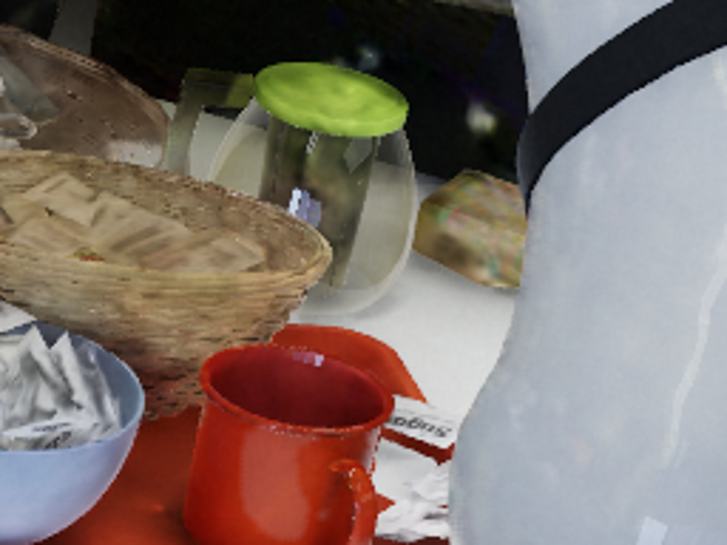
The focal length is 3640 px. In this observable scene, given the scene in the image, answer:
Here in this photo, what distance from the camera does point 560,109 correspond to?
90.9 centimetres

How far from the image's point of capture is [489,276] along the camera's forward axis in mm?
2040

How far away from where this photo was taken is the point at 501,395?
2.852 feet

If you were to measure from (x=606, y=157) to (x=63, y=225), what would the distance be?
3.238 ft

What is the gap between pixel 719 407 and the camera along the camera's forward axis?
842 millimetres

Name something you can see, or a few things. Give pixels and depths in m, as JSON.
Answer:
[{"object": "red cup", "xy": [305, 503], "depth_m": 1.661}, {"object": "green lid", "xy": [370, 114], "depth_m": 1.937}]

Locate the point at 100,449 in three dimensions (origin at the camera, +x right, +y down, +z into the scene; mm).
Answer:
(-116, 79, 1610)

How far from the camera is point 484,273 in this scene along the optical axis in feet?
6.696

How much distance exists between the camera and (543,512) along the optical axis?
848 mm

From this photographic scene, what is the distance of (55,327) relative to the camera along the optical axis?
5.613ft

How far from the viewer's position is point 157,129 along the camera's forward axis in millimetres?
2065

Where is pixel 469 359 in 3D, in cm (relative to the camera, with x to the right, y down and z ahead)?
(5.7, 4.6, 195.3)
